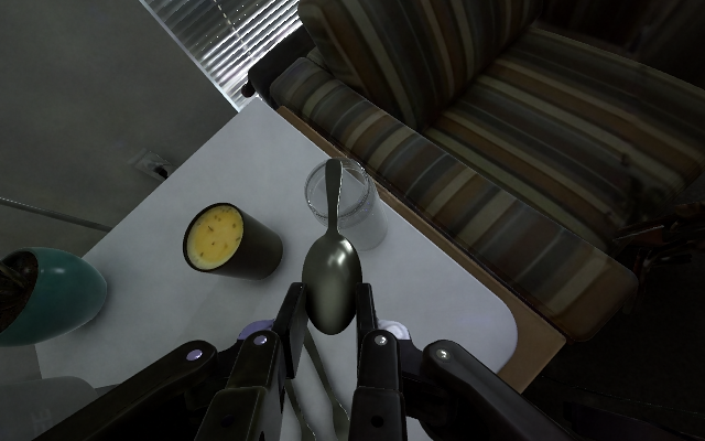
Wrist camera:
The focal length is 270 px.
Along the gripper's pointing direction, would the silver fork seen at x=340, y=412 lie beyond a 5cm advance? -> Yes
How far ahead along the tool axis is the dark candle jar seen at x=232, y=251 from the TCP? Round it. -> 18cm
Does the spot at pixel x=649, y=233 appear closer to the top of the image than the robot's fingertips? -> Yes
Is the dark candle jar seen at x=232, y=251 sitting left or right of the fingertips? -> Left
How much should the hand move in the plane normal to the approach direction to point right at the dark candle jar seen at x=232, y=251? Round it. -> 13cm left, 5cm down
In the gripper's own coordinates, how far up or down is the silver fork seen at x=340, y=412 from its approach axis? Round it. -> 22cm down
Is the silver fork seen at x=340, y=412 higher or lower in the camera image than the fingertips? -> Lower
